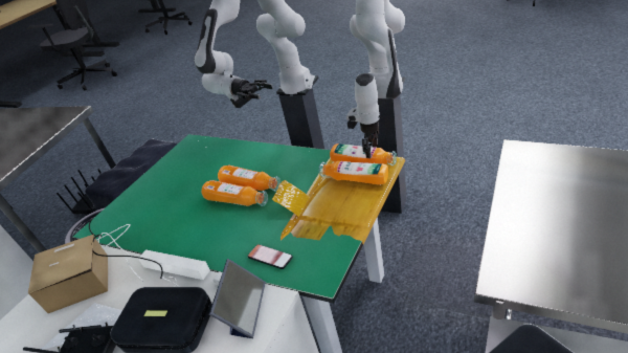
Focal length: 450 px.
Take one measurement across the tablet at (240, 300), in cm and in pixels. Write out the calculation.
True size ~ 15.7 cm
Edges: (215, 292), (260, 306)
Apparent size = sqrt((260 - 215)**2 + (306 - 292)**2) = 47 px
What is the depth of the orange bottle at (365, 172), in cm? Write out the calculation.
True size ~ 26.4 cm
Edges: (325, 171), (388, 174)
Apparent size = sqrt((388 - 325)**2 + (174 - 171)**2) = 63 px
Distance from the camera = focal length * true size / apparent size = 450 * 26.4 / 63 = 188.6 cm
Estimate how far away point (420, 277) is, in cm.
237.1
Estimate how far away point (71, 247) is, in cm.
162.3
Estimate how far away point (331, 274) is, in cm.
152.1
